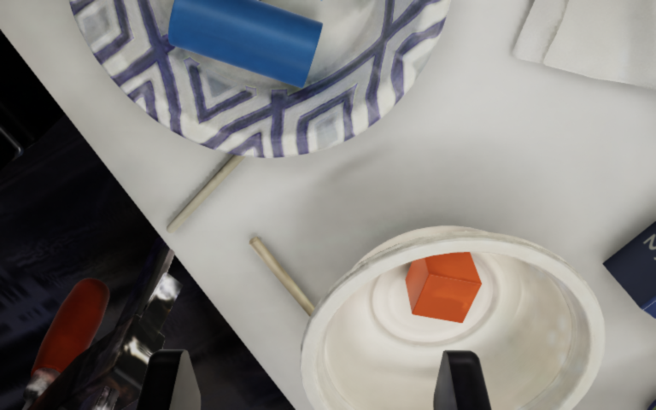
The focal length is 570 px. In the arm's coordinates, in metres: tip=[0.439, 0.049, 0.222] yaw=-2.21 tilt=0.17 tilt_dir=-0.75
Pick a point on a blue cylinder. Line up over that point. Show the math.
Blue cylinder: pixel (196, 29)
Going straight down, the gripper lands at: (315, 110)
Offset right in the picture ≈ -0.048 m
Offset up in the picture ≈ 0.036 m
Picture right, in the arm's axes = (cos(yaw), sin(yaw)) = (cos(-2.21), sin(-2.21)) = (-0.597, -0.803)
Picture up, in the arm's axes = (-sin(yaw), cos(yaw)) = (0.803, -0.597)
Move = offset right · picture right + offset up · picture up = -0.048 · (-0.597, -0.803) + 0.036 · (0.803, -0.597) = (0.058, 0.017) m
Goal = tip + move = (0.439, 0.049) + (0.058, 0.017) = (0.497, 0.066) m
Distance to move = √(0.058² + 0.017²) = 0.060 m
Lined up before moving (within 0.02 m)? 0.060 ≥ 0.02, so no
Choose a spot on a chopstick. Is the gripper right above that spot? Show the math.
Chopstick: pixel (228, 168)
Going straight down, the gripper lands at: (315, 110)
Offset right in the picture ≈ -0.045 m
Offset up in the picture ≈ -0.040 m
Picture right, in the arm's axes = (cos(yaw), sin(yaw)) = (cos(-2.21), sin(-2.21)) = (-0.597, -0.803)
Picture up, in the arm's axes = (-sin(yaw), cos(yaw)) = (0.803, -0.597)
Move = offset right · picture right + offset up · picture up = -0.045 · (-0.597, -0.803) + (-0.040) · (0.803, -0.597) = (-0.005, 0.060) m
Goal = tip + move = (0.439, 0.049) + (-0.005, 0.060) = (0.434, 0.109) m
Distance to move = √((-0.005)² + 0.060²) = 0.060 m
Lined up (within 0.02 m)? 0.060 ≥ 0.02, so no
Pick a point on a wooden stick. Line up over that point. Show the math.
Wooden stick: pixel (256, 246)
Going straight down, the gripper lands at: (315, 110)
Offset right in the picture ≈ -0.034 m
Offset up in the picture ≈ -0.089 m
Picture right, in the arm's axes = (cos(yaw), sin(yaw)) = (cos(-2.21), sin(-2.21)) = (-0.597, -0.803)
Picture up, in the arm's axes = (-sin(yaw), cos(yaw)) = (0.803, -0.597)
Move = offset right · picture right + offset up · picture up = -0.034 · (-0.597, -0.803) + (-0.089) · (0.803, -0.597) = (-0.051, 0.080) m
Goal = tip + move = (0.439, 0.049) + (-0.051, 0.080) = (0.388, 0.129) m
Distance to move = √((-0.051)² + 0.080²) = 0.095 m
Lined up before moving (within 0.02 m)? 0.095 ≥ 0.02, so no
